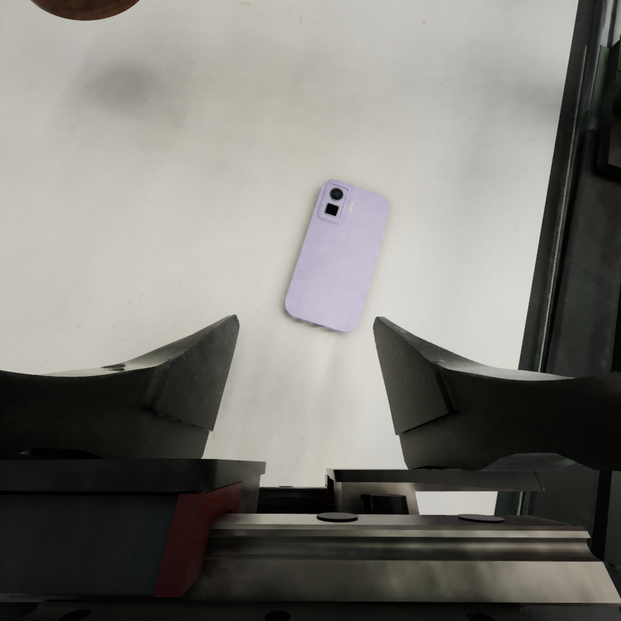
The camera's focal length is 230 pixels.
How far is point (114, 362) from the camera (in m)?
0.211
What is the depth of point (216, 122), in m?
0.253
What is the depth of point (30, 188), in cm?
22.6
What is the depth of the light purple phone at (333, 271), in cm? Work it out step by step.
Physical size ≈ 15.2 cm
Edge pixels: (317, 325), (360, 187)
Apparent size = √((360 − 317)² + (325 − 187)²) = 145 px
Depth = focal length × physical size ÷ apparent size = 230 × 15.2 ÷ 145 = 24.1 cm
